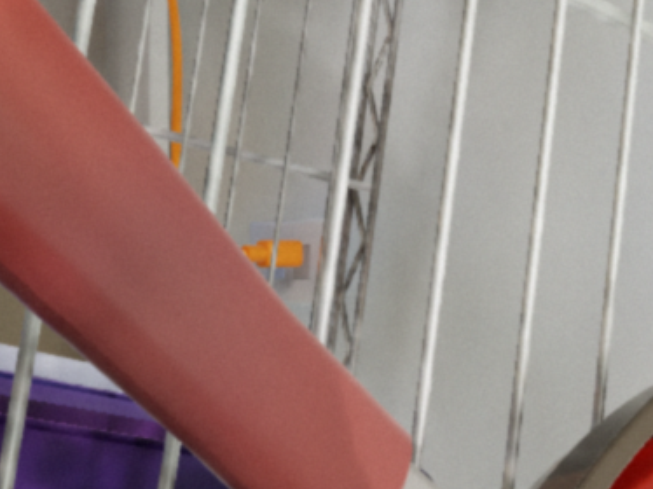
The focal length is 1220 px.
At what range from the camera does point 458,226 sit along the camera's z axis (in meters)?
0.974

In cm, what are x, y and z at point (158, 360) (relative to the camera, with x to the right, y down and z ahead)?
(-2.2, 1.5, 16.5)

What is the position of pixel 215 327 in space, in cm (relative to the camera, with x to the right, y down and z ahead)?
(-1.5, 1.1, 17.0)

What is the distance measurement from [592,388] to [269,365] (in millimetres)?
728

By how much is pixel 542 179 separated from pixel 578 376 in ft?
2.050

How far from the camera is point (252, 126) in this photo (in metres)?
1.186

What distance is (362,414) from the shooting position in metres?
0.190

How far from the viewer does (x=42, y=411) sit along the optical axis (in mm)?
361

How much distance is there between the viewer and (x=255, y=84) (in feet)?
3.880

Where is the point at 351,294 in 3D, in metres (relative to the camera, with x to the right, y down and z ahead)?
(0.023, 0.044, 1.073)

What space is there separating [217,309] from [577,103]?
29.40 inches

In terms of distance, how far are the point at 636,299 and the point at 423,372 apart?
0.618 m

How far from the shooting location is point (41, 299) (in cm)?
15.6

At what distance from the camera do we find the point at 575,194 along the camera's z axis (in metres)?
0.883

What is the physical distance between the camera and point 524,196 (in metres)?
0.921

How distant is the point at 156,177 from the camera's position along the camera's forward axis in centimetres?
16.3
